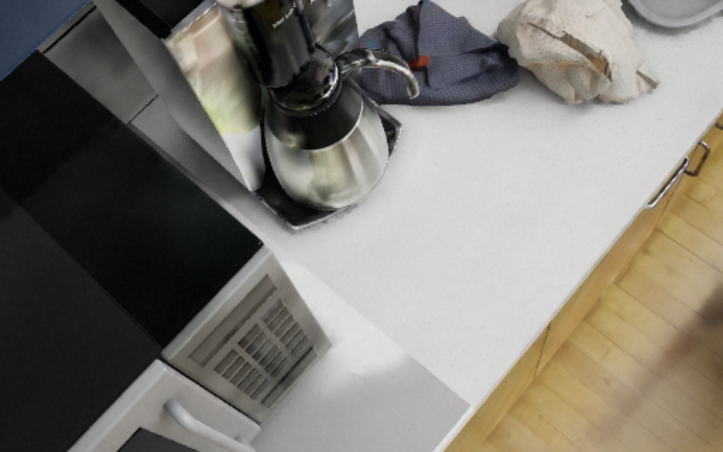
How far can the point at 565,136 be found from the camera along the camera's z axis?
3.345ft

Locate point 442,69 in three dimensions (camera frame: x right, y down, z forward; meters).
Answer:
(0.109, -0.209, 1.044)

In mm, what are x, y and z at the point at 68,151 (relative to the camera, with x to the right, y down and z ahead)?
(-270, -68, 719)

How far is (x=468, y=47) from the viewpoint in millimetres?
1048

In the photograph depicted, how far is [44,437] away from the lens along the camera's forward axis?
616 millimetres

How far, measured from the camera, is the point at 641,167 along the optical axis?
988mm

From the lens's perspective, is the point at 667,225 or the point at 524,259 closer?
the point at 524,259

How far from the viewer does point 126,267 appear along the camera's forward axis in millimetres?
665

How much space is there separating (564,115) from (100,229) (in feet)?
2.05

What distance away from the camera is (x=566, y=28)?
3.171 feet

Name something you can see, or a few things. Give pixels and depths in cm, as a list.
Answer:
- coffee carafe [350,139]: 90.6 cm
- cream cloth [585,30]: 96.3 cm

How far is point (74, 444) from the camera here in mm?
613

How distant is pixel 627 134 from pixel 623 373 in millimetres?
863

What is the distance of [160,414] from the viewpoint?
0.67 m

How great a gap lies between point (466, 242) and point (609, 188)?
192 mm

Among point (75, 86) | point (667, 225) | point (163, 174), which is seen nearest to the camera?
point (163, 174)

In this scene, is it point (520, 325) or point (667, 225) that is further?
point (667, 225)

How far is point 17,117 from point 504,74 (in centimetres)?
60.4
